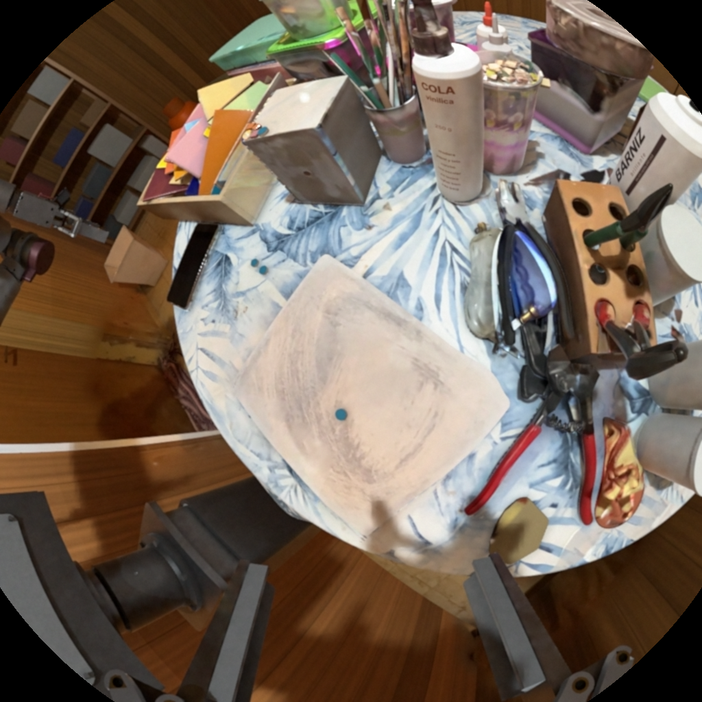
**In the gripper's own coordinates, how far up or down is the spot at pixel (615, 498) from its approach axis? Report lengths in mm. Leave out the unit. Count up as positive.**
-91

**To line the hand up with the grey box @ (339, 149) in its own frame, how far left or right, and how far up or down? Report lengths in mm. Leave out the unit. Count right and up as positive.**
[-21, 274]

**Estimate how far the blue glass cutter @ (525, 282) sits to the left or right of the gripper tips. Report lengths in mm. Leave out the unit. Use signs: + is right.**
168

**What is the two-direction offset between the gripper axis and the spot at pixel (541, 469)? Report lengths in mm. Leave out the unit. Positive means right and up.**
[197, -63]

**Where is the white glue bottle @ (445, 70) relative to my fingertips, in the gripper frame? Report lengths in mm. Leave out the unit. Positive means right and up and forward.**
[63, 290, 87]

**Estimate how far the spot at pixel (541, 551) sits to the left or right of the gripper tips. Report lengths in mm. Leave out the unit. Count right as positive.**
213

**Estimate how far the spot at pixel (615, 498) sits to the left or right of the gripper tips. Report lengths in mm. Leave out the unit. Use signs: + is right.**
289

